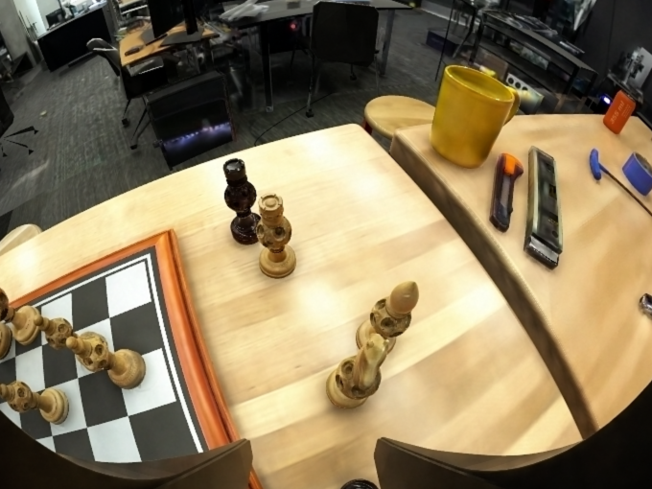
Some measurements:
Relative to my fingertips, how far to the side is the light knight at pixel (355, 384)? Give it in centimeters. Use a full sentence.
The arm's lateral step to align the jaws with the light knight at pixel (355, 384) is 2.2 cm to the right.

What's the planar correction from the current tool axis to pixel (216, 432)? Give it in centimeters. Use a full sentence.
Aligning the claw with pixel (216, 432) in the gripper's frame takes 5.9 cm to the left and 5.5 cm down.

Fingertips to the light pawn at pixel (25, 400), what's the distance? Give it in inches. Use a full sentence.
The gap between the jaw tips and the light pawn at pixel (25, 400) is about 7.3 in.

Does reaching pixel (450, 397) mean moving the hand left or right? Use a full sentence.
The side of the gripper that pixel (450, 397) is on is the right.

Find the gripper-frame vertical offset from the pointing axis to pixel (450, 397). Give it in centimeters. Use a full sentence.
The TCP, moving up or down in the gripper's own frame to center on pixel (450, 397), needs to go 5.6 cm down.

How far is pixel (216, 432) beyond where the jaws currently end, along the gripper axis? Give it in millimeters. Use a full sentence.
Ignoring sideways offset, pixel (216, 432) is ahead of the fingertips along the approach axis by 52 mm.

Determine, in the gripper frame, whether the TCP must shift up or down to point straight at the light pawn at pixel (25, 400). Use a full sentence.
In the end effector's frame, pointing straight at the light pawn at pixel (25, 400) requires the gripper to move down.

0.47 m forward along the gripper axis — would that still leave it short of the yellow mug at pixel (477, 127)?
Nope

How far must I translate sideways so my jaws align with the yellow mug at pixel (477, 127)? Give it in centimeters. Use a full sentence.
The arm's lateral step to align the jaws with the yellow mug at pixel (477, 127) is 18.1 cm to the right.

